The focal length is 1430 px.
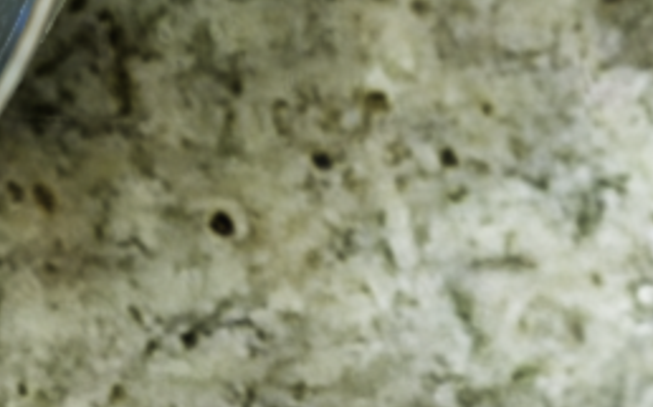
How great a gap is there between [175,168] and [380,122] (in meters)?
0.050

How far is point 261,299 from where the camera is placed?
329 millimetres

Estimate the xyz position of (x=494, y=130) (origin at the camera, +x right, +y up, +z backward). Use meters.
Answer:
(0.035, 0.015, -0.294)

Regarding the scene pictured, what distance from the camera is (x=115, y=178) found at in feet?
1.084

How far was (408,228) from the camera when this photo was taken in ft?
1.016

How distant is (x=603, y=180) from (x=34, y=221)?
0.135m

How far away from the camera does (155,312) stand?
34.0 centimetres

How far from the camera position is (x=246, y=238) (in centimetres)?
32.4

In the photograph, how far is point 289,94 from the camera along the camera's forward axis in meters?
0.307

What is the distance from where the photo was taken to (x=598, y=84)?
0.927 feet

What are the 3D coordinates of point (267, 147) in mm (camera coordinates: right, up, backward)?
(-13, 12, -314)

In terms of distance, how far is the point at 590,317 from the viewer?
0.302 meters

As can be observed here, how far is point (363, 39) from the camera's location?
0.974ft

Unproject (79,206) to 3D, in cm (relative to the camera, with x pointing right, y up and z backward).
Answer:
(-5.6, 0.0, -33.6)
